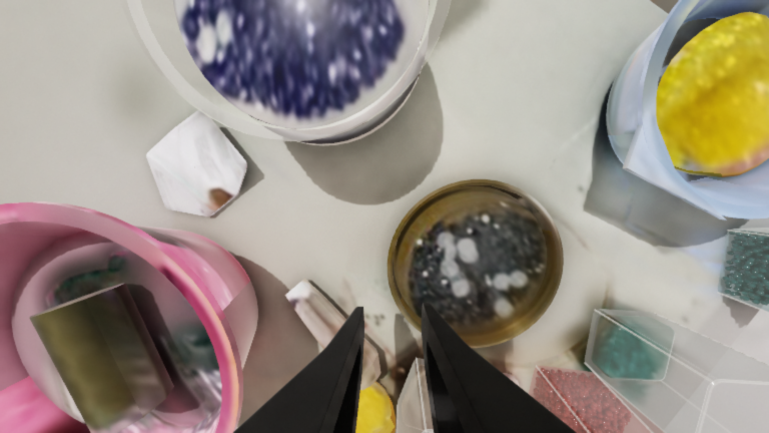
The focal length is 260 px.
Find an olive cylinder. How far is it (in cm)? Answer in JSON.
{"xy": [87, 357], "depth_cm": 10.6}
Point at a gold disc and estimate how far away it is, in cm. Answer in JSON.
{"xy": [460, 264], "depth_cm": 16.3}
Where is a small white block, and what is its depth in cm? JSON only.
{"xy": [184, 177], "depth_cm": 15.9}
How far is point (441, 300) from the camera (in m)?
0.168
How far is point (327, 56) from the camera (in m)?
0.092
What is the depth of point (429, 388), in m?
0.093
